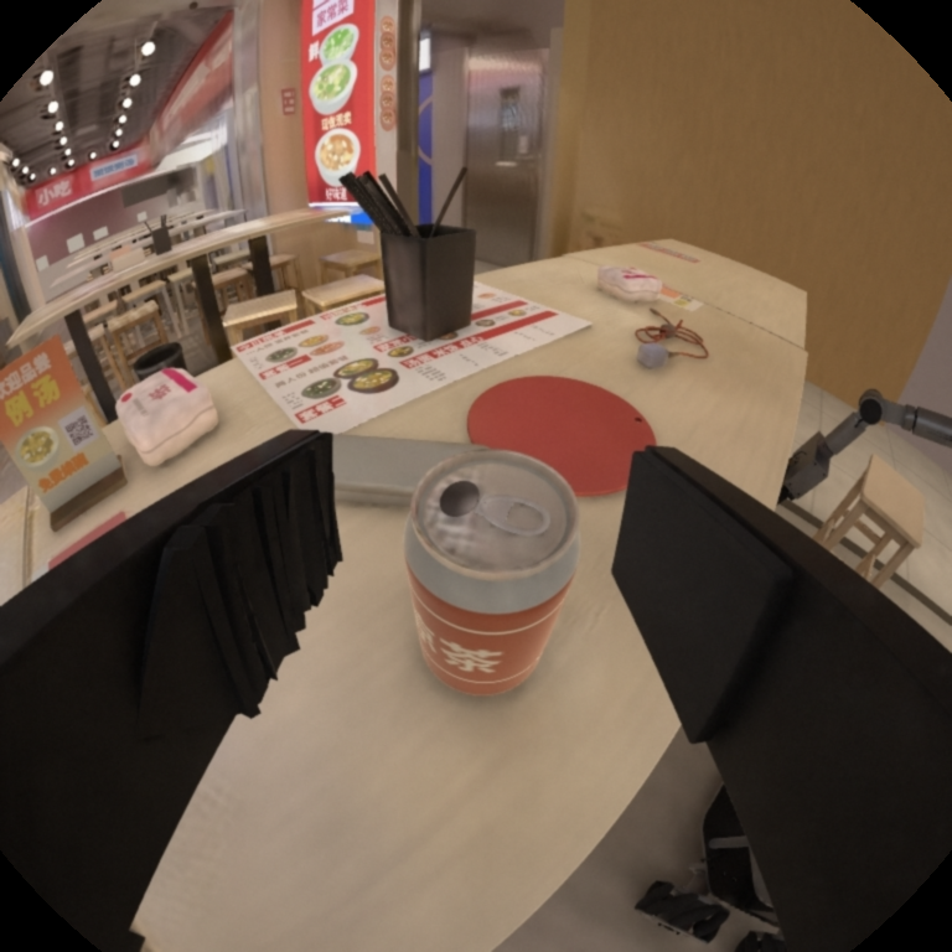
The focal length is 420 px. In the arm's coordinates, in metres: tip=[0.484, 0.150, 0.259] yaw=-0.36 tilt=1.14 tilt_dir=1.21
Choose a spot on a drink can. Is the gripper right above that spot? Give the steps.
Drink can: pixel (466, 569)
Going straight down, the gripper lands at: (467, 716)
Offset right in the picture ≈ -0.002 m
Offset up in the picture ≈ 0.014 m
Picture right, in the arm's axes = (cos(yaw), sin(yaw)) = (cos(-0.36), sin(-0.36)) = (0.936, -0.352)
Picture up, in the arm's axes = (-sin(yaw), cos(yaw)) = (0.352, 0.936)
Move = offset right × picture right + offset up × picture up = -0.002 × (0.936, -0.352) + 0.014 × (0.352, 0.936) = (0.003, 0.014) m
Goal = tip + move = (0.484, 0.150) + (0.003, 0.014) = (0.487, 0.164) m
Distance to move = √(0.003² + 0.014²) = 0.014 m
Lined up (within 0.02 m)? 0.014 < 0.02, so yes
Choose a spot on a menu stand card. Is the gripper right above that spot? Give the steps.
Menu stand card: pixel (42, 431)
Going straight down, the gripper lands at: (467, 716)
Offset right in the picture ≈ -0.383 m
Offset up in the picture ≈ 0.120 m
Picture right, in the arm's axes = (cos(yaw), sin(yaw)) = (cos(-0.36), sin(-0.36)) = (0.936, -0.352)
Picture up, in the arm's axes = (-sin(yaw), cos(yaw)) = (0.352, 0.936)
Move = offset right × picture right + offset up × picture up = -0.383 × (0.936, -0.352) + 0.120 × (0.352, 0.936) = (-0.316, 0.247) m
Goal = tip + move = (0.484, 0.150) + (-0.316, 0.247) = (0.168, 0.397) m
Distance to move = √((-0.316)² + 0.247²) = 0.401 m
Lined up (within 0.02 m)? 0.401 ≥ 0.02, so no
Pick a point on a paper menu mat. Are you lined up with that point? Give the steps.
Paper menu mat: pixel (324, 373)
Going straight down, the gripper lands at: (467, 716)
Offset right in the picture ≈ -0.177 m
Offset up in the picture ≈ 0.334 m
Picture right, in the arm's axes = (cos(yaw), sin(yaw)) = (cos(-0.36), sin(-0.36)) = (0.936, -0.352)
Picture up, in the arm's axes = (-sin(yaw), cos(yaw)) = (0.352, 0.936)
Move = offset right × picture right + offset up × picture up = -0.177 × (0.936, -0.352) + 0.334 × (0.352, 0.936) = (-0.048, 0.375) m
Goal = tip + move = (0.484, 0.150) + (-0.048, 0.375) = (0.436, 0.525) m
Distance to move = √((-0.048)² + 0.375²) = 0.378 m
Lined up (within 0.02 m)? 0.378 ≥ 0.02, so no
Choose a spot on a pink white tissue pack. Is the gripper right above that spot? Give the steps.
Pink white tissue pack: pixel (151, 428)
Going straight down, the gripper lands at: (467, 716)
Offset right in the picture ≈ -0.294 m
Offset up in the picture ≈ 0.178 m
Picture right, in the arm's axes = (cos(yaw), sin(yaw)) = (cos(-0.36), sin(-0.36)) = (0.936, -0.352)
Picture up, in the arm's axes = (-sin(yaw), cos(yaw)) = (0.352, 0.936)
Move = offset right × picture right + offset up × picture up = -0.294 × (0.936, -0.352) + 0.178 × (0.352, 0.936) = (-0.213, 0.270) m
Goal = tip + move = (0.484, 0.150) + (-0.213, 0.270) = (0.271, 0.420) m
Distance to move = √((-0.213)² + 0.270²) = 0.344 m
Lined up (within 0.02 m)? 0.344 ≥ 0.02, so no
